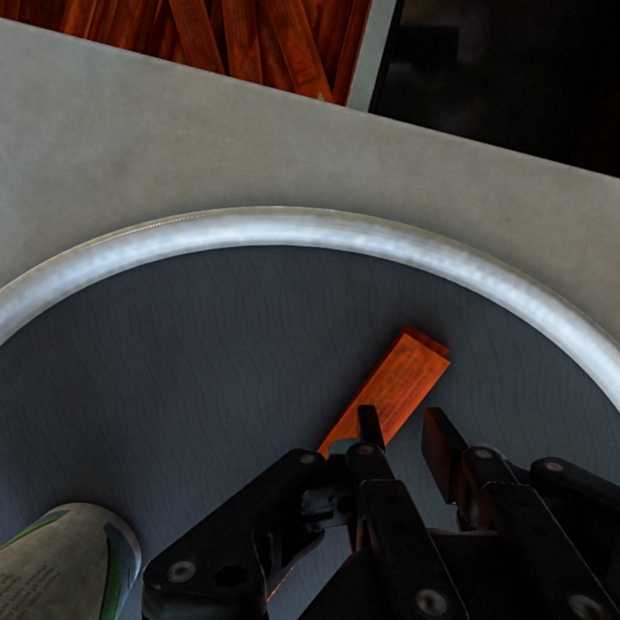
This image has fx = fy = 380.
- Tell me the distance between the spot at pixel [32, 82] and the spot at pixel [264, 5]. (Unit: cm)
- Estimated: 18.3 cm.
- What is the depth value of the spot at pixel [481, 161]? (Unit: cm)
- Somewhere near 18.4 cm.
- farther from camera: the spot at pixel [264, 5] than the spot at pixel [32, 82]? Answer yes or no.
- Yes
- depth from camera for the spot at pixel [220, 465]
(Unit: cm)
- Its depth is about 19.1 cm.
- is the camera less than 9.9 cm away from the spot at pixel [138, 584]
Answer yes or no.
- No
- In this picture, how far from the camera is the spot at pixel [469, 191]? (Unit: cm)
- Maybe 18.7 cm.
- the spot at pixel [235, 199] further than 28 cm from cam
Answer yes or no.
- No
